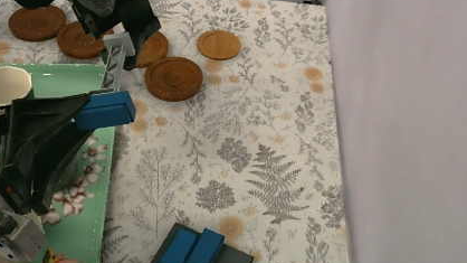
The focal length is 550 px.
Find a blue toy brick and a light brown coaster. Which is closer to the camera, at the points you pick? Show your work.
Blue toy brick: pixel (203, 250), depth ≈ 75.9 cm
Light brown coaster: pixel (220, 47), depth ≈ 112.0 cm
Compare the depths: 75.9 < 112.0
Answer: blue toy brick
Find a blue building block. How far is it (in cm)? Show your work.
Location: (112, 105)
Edge pixels: (77, 114), (134, 106)
Span in the image = √((134 - 77)² + (114 - 106)²) = 58 px
Actual span ≈ 6.2 cm
Distance from the camera = focal length · actual span / span in the image = 550 · 6.2 / 58 = 58.8 cm
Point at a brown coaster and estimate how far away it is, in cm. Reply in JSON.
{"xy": [49, 17], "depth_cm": 111.6}
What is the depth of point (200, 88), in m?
1.030
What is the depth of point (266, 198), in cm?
87.5
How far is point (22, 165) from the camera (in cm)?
53.3
